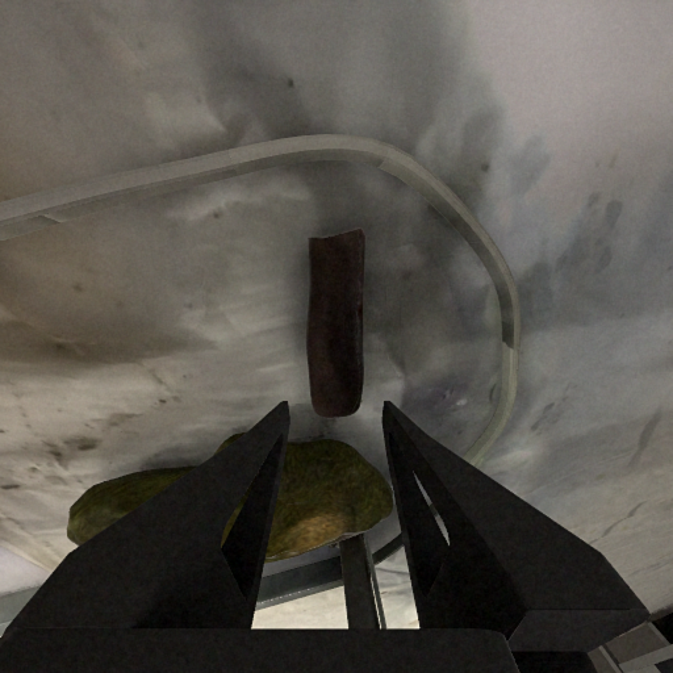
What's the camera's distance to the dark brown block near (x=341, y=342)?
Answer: roughly 10.5 centimeters
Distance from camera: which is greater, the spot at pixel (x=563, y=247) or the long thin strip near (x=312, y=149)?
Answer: the spot at pixel (x=563, y=247)
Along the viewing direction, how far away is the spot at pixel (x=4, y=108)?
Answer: roughly 7.3 centimeters
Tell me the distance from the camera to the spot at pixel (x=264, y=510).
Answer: roughly 8.1 centimeters
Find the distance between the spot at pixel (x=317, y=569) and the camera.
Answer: roughly 25.0 centimeters
